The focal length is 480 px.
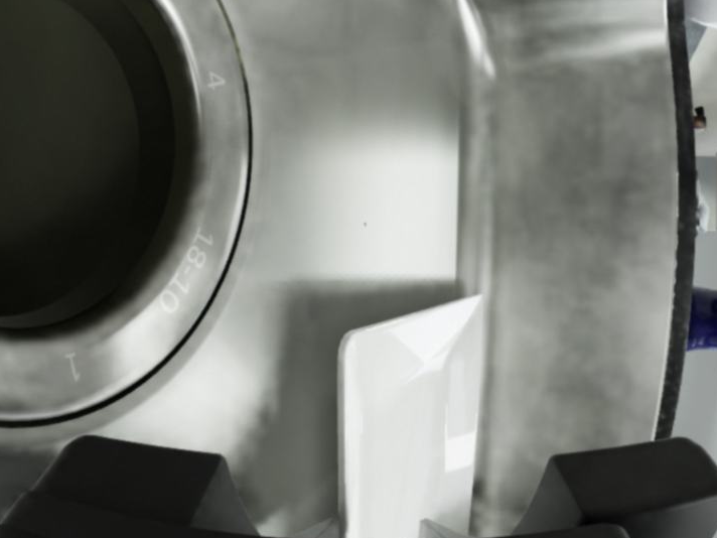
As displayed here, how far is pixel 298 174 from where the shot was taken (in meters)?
0.15

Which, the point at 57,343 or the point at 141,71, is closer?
the point at 57,343

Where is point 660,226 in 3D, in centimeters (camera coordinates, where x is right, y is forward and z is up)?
(18.2, 25.1, 2.4)

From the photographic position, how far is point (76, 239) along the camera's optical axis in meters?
0.12

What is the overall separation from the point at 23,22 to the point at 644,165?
0.30 m

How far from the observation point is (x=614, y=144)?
25.7 cm

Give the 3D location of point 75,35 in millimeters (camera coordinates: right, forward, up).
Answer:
(-78, 104, 61)

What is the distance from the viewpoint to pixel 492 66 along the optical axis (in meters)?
0.28

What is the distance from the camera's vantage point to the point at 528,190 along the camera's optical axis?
28.4cm

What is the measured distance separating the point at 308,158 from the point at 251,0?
54 mm

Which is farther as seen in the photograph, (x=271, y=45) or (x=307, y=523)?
(x=307, y=523)

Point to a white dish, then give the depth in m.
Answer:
(435, 390), 0.253 m

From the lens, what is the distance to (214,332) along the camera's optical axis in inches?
4.77

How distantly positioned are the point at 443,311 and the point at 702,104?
3.706 feet

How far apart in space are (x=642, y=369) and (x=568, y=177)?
0.13 m

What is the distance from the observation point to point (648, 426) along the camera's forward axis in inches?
10.38

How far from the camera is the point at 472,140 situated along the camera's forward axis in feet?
0.94

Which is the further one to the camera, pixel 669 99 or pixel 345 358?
pixel 669 99
